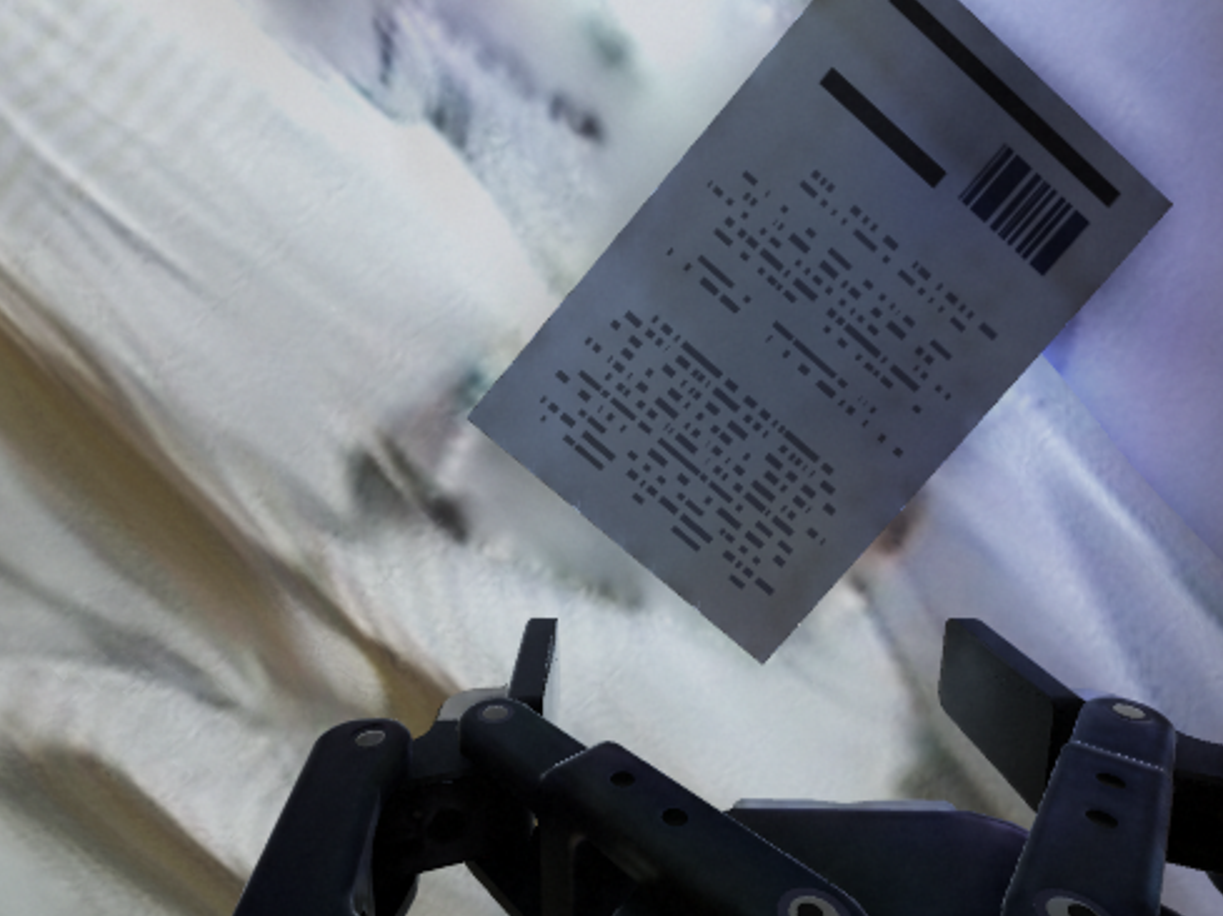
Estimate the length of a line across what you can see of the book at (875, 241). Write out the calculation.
True size: about 19.6 cm
Edge pixels: (621, 547), (1025, 63)
Size in the image = sqrt((1025 - 621)^2 + (547 - 63)^2) = 630 px
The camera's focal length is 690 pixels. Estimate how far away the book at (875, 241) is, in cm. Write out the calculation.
Distance = focal length * true size / size in the image = 690 * 19.6 / 630 = 21.5 cm
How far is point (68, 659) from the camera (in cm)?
25.1
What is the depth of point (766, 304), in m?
0.218
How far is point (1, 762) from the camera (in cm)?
25.0
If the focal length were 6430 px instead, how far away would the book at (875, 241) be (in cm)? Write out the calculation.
Distance = focal length * true size / size in the image = 6430 * 19.6 / 630 = 200.0 cm
